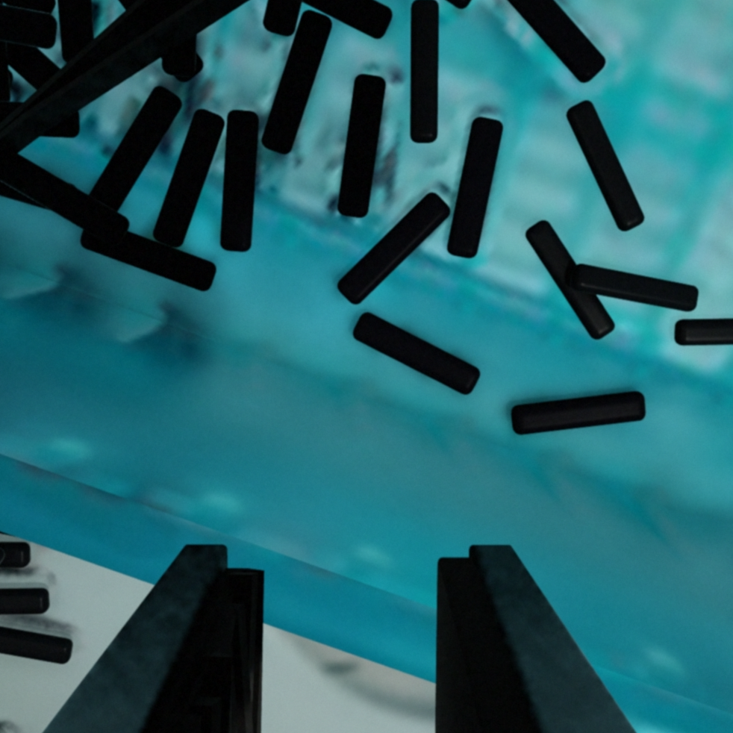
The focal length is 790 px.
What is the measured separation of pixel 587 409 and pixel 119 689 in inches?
4.91

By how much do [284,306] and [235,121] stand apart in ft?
0.12

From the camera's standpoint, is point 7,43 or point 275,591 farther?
point 7,43

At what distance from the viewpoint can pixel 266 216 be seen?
0.15 metres

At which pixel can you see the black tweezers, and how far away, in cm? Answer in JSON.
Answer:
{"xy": [151, 32], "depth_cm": 13.3}

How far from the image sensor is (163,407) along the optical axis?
12.2 cm

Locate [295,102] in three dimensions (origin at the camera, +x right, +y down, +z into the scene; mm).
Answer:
(-13, -50, 149)

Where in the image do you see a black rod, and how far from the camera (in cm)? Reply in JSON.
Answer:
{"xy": [554, 257], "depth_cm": 15.3}

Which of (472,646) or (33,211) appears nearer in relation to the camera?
(472,646)

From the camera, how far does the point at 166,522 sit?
9.9 cm

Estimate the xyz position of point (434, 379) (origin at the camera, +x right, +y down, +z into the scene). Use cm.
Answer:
(1.4, 0.3, 15.7)

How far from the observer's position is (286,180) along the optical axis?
15.4cm

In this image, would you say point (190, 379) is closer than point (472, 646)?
No

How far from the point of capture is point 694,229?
0.16 meters

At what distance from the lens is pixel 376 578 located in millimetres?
102

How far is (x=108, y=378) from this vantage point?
0.12 meters

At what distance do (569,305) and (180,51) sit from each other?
0.289 feet

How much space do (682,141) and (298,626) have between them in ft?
0.38

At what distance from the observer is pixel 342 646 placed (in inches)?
4.03
